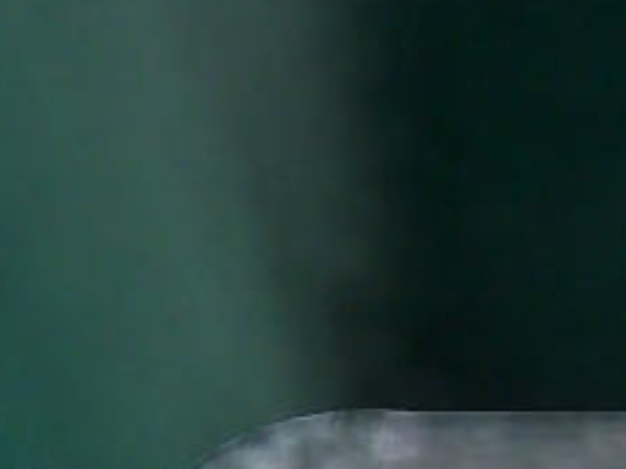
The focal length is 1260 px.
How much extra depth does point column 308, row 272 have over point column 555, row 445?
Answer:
7.4 centimeters.
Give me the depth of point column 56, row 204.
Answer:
It's about 18.3 centimeters away.
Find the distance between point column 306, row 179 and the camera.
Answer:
Point column 306, row 179 sits about 17.6 centimeters away.
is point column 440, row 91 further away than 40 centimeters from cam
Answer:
No
